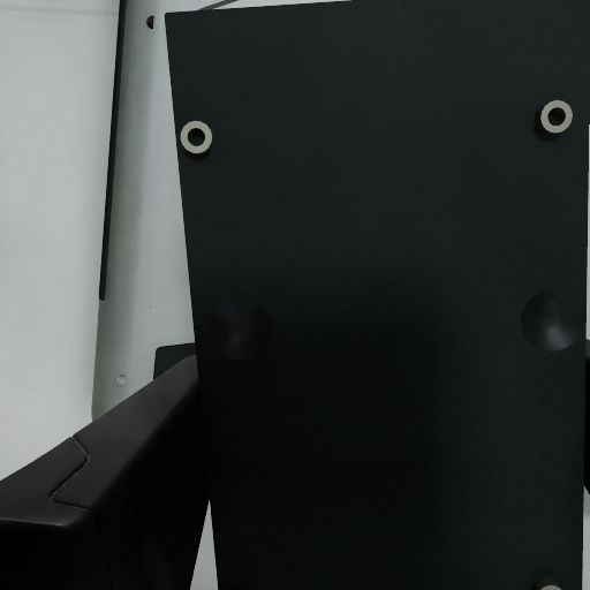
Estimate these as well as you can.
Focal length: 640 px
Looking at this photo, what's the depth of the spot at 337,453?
about 0.095 metres
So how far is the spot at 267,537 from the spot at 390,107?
about 0.065 metres
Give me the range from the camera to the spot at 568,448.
about 0.095 metres
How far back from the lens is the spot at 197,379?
about 0.095 metres
